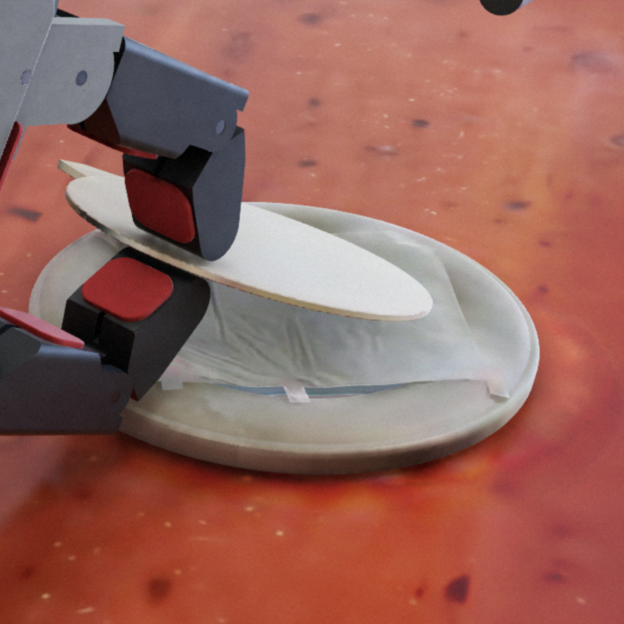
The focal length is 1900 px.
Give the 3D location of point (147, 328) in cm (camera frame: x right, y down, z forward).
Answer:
(-6.7, 0.7, 77.2)

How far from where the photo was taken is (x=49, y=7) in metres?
0.64

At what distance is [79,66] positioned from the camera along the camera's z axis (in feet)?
2.20

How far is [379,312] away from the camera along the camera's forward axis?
0.81 m

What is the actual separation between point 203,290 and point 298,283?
0.04 meters

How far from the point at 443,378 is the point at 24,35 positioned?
28.8 cm

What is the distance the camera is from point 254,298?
0.90 metres

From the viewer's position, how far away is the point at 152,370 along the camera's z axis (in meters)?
0.79

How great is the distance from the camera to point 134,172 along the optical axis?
30.47 inches

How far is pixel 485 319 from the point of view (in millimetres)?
901

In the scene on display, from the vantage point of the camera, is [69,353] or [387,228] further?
[387,228]

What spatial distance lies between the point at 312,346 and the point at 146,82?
20.2 cm

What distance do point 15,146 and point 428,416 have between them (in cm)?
24.8

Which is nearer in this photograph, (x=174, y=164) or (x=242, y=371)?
(x=174, y=164)

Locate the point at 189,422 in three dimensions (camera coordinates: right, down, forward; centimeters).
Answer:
(-5.2, 4.7, 80.1)

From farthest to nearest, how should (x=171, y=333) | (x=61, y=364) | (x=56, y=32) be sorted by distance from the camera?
(x=171, y=333), (x=61, y=364), (x=56, y=32)

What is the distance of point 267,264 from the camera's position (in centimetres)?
83.0

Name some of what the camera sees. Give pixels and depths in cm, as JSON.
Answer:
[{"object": "off-white round board", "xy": [341, 267], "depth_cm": 87.6}]
